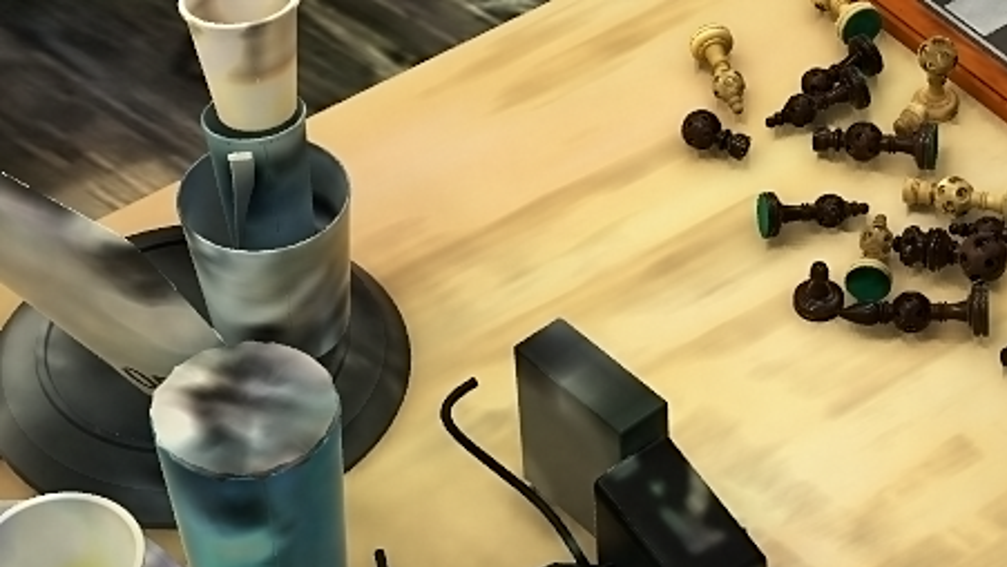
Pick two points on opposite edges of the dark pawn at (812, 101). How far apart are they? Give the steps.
Real span ≈ 6.6 cm
Endpoints: (768, 117), (866, 84)
Span in the image = √((866 - 768)² + (117 - 84)²) = 103 px
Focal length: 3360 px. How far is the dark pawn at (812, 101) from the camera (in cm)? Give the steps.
Depth = focal length × real span / span in the image = 3360 × 6.6 / 103 = 215.3 cm
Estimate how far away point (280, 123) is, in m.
1.907
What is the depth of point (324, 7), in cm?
374.7
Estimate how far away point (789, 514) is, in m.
1.935
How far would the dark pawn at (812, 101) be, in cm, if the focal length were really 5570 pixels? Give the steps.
Depth = focal length × real span / span in the image = 5570 × 6.6 / 103 = 356.9 cm
